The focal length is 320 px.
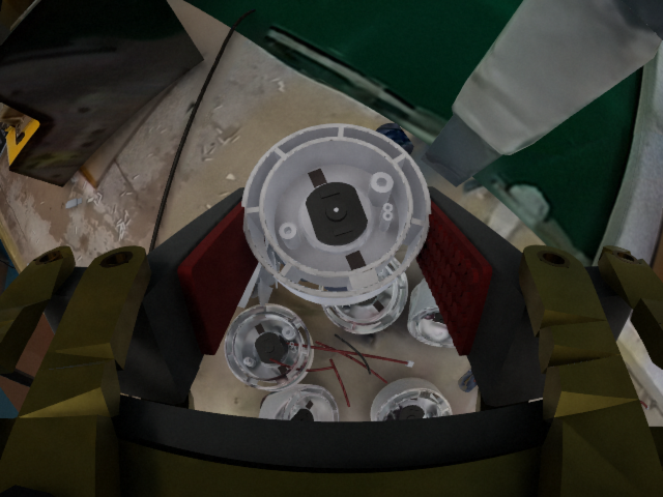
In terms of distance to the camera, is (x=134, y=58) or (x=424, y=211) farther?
(x=134, y=58)

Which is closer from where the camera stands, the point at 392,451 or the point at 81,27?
the point at 392,451

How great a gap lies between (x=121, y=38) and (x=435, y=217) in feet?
0.741

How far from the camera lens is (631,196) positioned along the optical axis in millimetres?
193

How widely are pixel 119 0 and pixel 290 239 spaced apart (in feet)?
0.635

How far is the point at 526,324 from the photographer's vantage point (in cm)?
4.1

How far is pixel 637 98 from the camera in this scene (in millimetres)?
215

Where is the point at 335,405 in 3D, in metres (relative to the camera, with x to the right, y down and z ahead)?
(0.002, 0.107, 0.198)

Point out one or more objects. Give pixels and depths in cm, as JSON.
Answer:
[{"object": "black cable", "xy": [193, 115], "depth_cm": 22.3}, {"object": "white housing", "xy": [326, 224], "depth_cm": 9.3}]

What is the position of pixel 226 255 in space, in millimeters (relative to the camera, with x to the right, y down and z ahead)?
(-24, 2, 71)

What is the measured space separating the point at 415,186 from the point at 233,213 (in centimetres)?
5.3

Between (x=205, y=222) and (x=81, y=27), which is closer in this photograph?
(x=205, y=222)

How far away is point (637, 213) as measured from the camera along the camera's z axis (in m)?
0.191

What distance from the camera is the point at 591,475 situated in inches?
0.48

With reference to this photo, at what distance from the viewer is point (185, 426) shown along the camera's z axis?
23 mm

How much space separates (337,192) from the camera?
0.311ft

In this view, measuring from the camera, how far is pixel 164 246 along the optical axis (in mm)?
59

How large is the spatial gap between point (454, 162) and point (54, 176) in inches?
12.79
